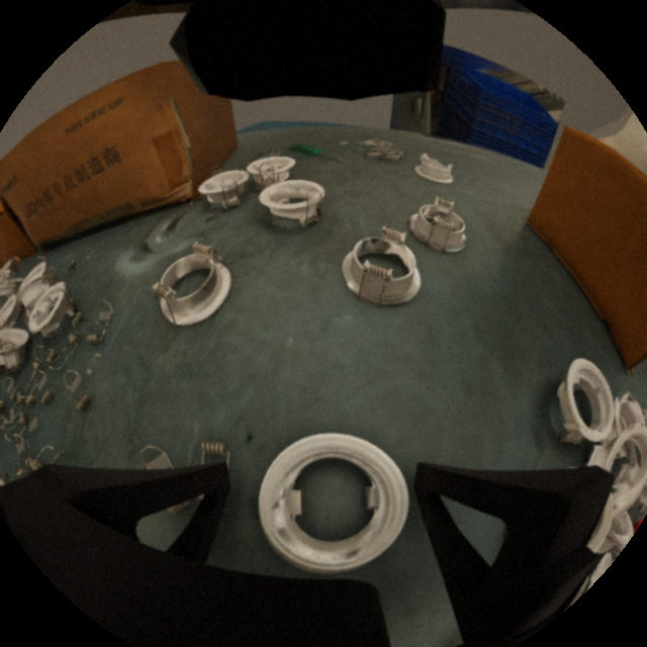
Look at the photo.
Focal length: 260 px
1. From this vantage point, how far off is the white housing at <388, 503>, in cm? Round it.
9 centimetres.
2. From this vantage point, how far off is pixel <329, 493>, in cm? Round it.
11 centimetres.
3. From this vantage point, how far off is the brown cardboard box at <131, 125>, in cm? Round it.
17 centimetres.
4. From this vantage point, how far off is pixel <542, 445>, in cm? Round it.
11 centimetres.
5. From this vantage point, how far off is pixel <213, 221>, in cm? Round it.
24 centimetres.
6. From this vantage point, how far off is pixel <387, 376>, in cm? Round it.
15 centimetres.
